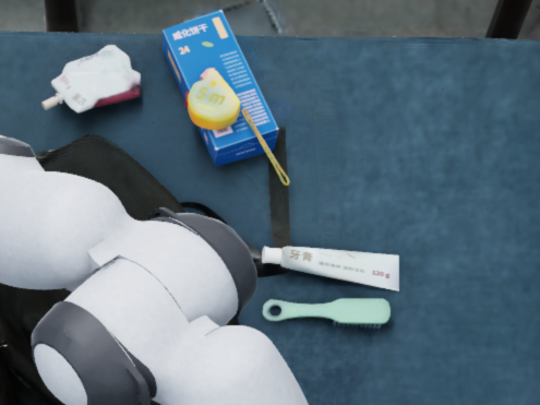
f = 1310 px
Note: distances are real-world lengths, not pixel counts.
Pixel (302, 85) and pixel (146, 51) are 0.8 feet apart.
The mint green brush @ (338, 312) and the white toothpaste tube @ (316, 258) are 0.3 feet apart.
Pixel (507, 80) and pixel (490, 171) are 0.5 feet apart.
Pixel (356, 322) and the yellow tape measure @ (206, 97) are 1.2 feet apart.
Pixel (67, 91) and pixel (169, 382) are 2.6 feet apart.
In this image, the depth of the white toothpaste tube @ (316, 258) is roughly 5.7 feet.
